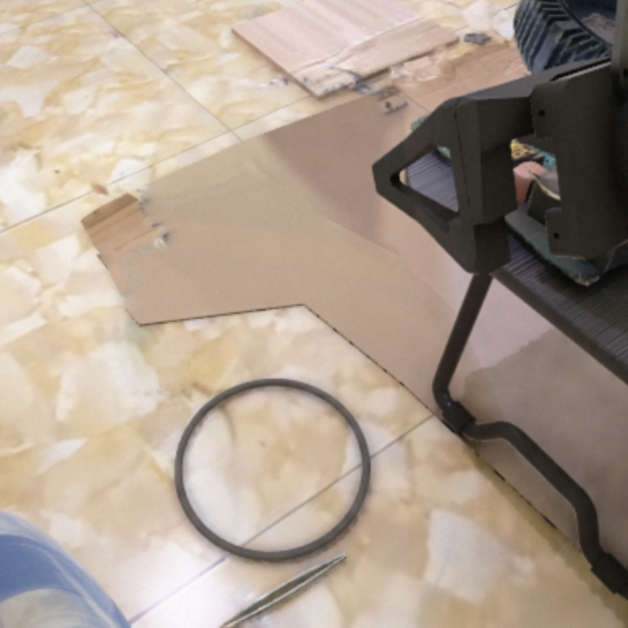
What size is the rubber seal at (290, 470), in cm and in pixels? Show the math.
Real size ≈ 17.5 cm
Edge pixels: (174, 470), (370, 470)
Apparent size = 370 − 174 = 196 px
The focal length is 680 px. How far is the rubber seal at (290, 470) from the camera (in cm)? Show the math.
Depth = focal length × real size / apparent size = 680 × 17.5 / 196 = 60.7 cm
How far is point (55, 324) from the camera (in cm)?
74.8
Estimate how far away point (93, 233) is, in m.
0.83
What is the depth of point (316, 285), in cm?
75.6
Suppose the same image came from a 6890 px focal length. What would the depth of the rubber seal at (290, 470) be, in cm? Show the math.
Depth = focal length × real size / apparent size = 6890 × 17.5 / 196 = 615.2 cm
